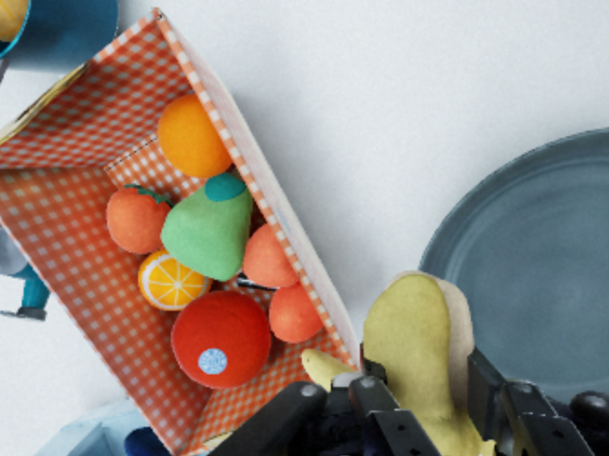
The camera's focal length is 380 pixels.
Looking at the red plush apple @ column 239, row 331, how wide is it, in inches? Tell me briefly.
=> Maybe 3.0 in.
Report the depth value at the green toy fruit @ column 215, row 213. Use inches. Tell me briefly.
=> Close to 10.8 in.
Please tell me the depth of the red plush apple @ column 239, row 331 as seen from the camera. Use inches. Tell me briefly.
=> Estimated at 11.6 in.
